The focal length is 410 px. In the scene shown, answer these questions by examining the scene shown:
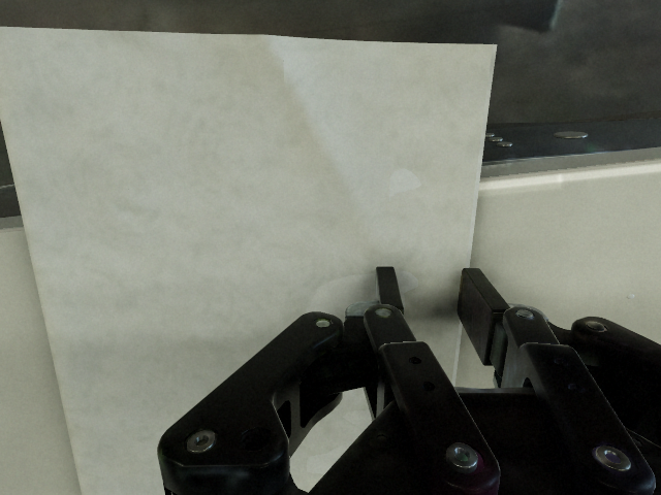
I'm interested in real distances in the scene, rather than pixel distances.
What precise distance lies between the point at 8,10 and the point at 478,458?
1.314m

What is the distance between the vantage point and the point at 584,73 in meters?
0.899

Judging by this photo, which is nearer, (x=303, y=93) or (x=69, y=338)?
(x=303, y=93)

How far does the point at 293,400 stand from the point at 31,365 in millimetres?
166

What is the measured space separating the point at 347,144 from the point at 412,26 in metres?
0.902

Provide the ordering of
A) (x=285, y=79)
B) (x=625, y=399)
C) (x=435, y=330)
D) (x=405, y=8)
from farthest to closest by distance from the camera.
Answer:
(x=405, y=8) > (x=435, y=330) > (x=285, y=79) > (x=625, y=399)

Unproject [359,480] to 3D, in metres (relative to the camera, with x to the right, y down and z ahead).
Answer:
(0.005, 0.041, 0.070)

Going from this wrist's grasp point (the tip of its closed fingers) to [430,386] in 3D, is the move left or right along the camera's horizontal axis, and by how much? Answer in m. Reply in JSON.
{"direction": "left", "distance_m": 0.018}

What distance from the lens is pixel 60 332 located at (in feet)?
0.613

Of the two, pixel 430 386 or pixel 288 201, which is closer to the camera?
pixel 430 386

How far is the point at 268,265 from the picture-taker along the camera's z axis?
0.169m

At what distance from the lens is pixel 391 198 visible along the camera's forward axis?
0.515ft

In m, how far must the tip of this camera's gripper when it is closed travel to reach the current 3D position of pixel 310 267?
0.048

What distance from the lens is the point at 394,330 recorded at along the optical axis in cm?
11.1

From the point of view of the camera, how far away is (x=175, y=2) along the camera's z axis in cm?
93.6

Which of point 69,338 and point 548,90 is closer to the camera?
point 69,338

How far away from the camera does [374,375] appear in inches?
4.76

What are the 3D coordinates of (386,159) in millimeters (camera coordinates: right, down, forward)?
(21, -33, 152)

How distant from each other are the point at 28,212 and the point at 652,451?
214mm

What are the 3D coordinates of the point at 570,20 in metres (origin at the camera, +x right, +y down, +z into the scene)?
(0.535, -0.507, 0.871)

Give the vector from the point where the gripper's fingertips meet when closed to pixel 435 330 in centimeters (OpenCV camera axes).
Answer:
(0.6, 1.9, 0.5)

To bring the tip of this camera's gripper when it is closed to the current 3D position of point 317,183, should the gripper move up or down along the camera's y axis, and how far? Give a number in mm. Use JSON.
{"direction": "up", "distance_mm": 42}

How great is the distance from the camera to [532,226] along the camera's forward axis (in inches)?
6.32

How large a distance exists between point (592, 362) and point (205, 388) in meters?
0.158

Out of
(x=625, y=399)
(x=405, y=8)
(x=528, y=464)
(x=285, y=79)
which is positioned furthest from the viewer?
(x=405, y=8)

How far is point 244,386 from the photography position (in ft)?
0.297

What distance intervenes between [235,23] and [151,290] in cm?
93.5
